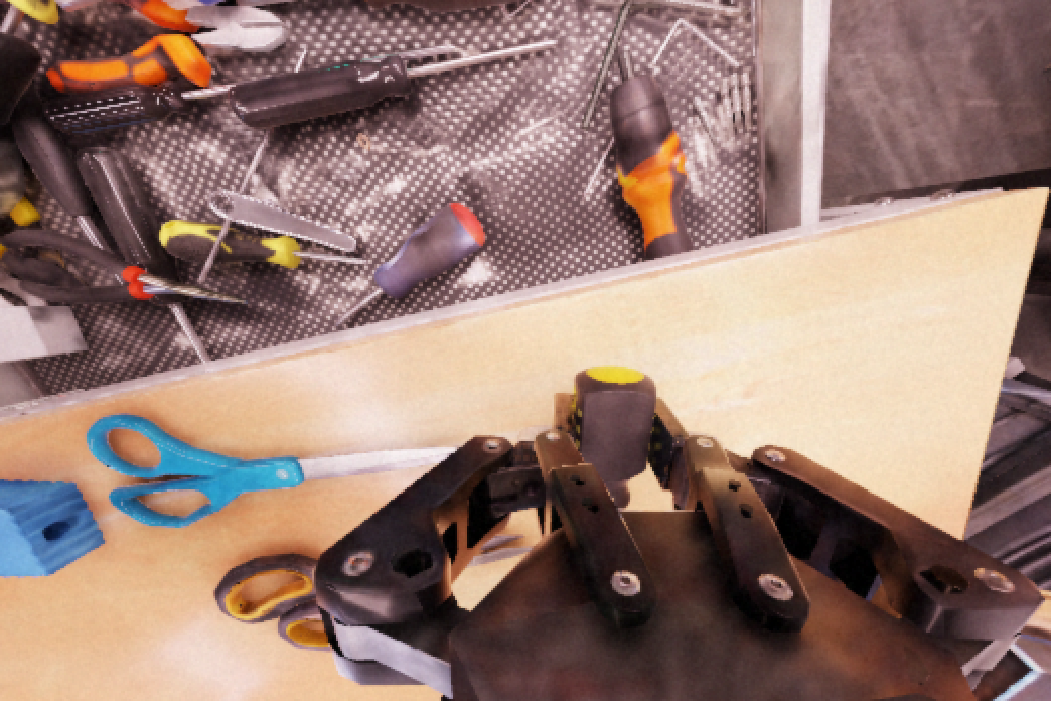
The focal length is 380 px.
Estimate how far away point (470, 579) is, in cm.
24.1
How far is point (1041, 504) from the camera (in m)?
0.459
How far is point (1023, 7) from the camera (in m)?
0.817
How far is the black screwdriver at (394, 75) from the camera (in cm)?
22.4
